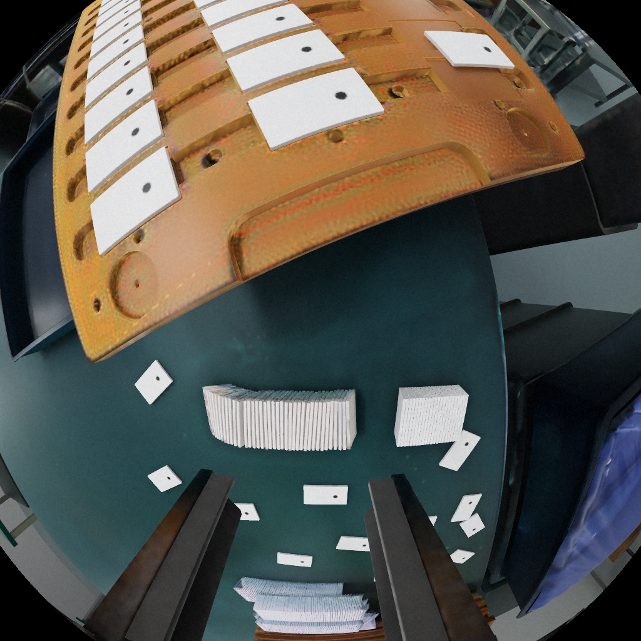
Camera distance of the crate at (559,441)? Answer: 0.222 m
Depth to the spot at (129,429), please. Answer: 0.187 m
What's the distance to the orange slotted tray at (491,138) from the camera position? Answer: 0.060 m
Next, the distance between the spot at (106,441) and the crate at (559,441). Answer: 0.517 m
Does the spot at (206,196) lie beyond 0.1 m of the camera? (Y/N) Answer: N
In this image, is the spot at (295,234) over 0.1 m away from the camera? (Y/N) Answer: N
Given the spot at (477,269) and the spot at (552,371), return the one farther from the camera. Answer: The spot at (552,371)
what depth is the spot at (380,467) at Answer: 0.184 m
